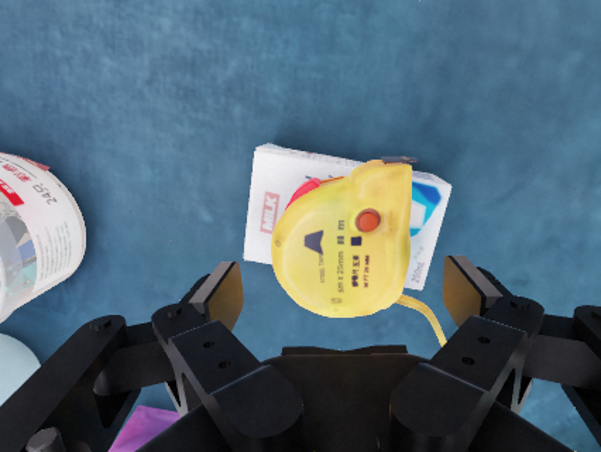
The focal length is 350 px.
[INFO] fingers closest to the clear round tub at (10,184) or the surface at (330,238): the surface at (330,238)
[INFO] left-right and up-down from the tool axis to the surface at (435,209): right 5.1 cm, up 1.8 cm
[INFO] L/R offset from the fingertips to the tape measure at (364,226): right 1.0 cm
[INFO] Tool tip up/down in camera frame to the tape measure: up
[INFO] the tape measure ahead of fingertips along the tool axis: 0.9 cm
